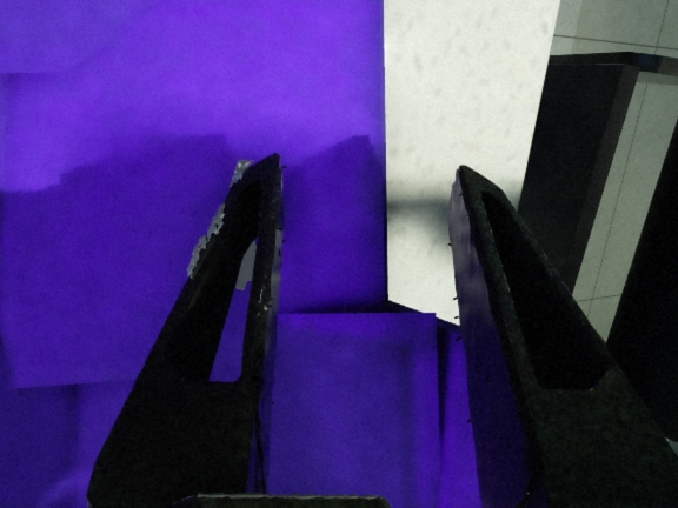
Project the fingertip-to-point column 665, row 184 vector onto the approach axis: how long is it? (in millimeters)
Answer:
approx. 173 millimetres
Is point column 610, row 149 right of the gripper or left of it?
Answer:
right
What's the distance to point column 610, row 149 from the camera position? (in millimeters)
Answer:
approx. 295 millimetres
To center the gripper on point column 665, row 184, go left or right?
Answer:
right
